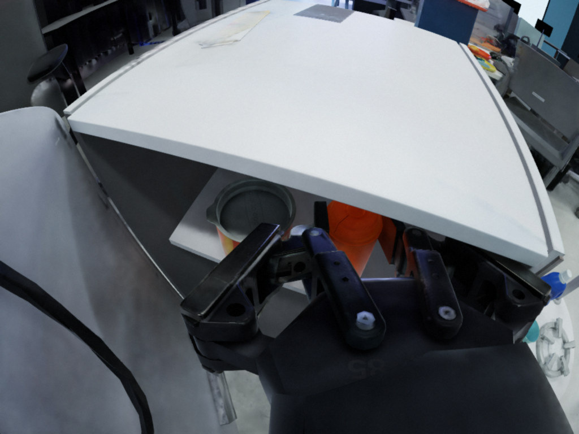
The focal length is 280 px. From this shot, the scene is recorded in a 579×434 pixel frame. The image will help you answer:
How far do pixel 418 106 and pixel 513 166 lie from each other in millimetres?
58

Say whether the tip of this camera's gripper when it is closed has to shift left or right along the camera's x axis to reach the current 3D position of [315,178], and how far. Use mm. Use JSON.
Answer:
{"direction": "left", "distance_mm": 29}

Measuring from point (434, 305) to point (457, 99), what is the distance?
0.435 feet

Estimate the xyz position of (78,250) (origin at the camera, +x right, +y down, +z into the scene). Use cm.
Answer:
(-11.0, 1.8, 11.5)

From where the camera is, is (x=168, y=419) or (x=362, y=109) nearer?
(x=362, y=109)

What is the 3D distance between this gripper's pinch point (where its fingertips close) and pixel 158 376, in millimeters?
183

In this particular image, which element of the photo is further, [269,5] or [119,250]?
[269,5]

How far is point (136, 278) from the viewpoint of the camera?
192 millimetres

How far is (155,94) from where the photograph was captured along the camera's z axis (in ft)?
0.395

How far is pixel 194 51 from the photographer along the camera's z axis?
15.6 cm

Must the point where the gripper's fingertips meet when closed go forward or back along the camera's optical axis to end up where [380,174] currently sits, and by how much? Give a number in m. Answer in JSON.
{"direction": "back", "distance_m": 0.076}

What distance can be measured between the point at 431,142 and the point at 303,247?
0.073 metres

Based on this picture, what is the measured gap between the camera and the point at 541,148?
33.99 inches

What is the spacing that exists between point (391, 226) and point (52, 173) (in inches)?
6.88

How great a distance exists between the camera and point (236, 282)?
90 millimetres

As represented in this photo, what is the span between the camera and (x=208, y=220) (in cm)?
20.5

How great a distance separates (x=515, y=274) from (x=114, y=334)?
0.659 feet

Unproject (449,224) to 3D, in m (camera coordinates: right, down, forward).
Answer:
(0.054, 0.003, 0.084)

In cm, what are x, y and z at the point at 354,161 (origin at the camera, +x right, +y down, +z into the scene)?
(2.3, -2.0, 9.5)

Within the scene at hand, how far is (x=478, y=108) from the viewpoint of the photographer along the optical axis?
5.33 inches

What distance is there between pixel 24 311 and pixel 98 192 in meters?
0.108

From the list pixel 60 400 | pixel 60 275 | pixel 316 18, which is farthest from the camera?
pixel 316 18

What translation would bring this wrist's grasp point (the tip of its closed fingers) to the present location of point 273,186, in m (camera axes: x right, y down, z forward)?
(-0.051, -0.025, 0.065)

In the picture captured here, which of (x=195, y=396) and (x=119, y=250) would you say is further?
(x=195, y=396)

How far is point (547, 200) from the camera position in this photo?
0.089 metres

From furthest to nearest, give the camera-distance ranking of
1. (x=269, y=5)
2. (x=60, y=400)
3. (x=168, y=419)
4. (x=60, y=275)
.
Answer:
(x=269, y=5)
(x=168, y=419)
(x=60, y=275)
(x=60, y=400)

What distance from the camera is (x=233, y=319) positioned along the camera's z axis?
0.247ft
